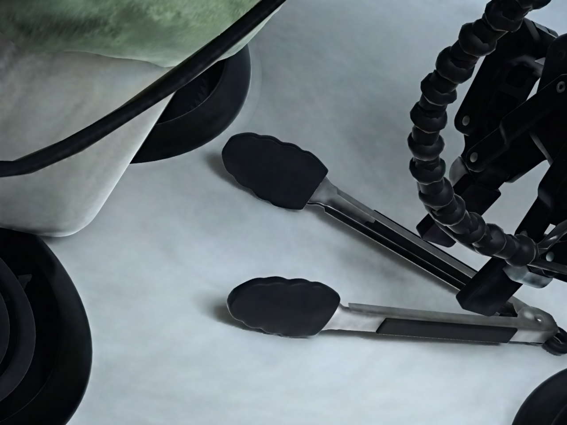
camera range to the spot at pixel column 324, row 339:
996 mm
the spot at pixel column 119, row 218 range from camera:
1002 mm
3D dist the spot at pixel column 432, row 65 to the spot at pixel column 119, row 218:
275 mm
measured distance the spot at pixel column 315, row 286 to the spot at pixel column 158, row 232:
85 mm
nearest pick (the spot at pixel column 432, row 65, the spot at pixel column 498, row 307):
the spot at pixel column 498, row 307
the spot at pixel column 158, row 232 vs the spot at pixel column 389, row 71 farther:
the spot at pixel column 389, row 71
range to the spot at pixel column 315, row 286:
966 mm
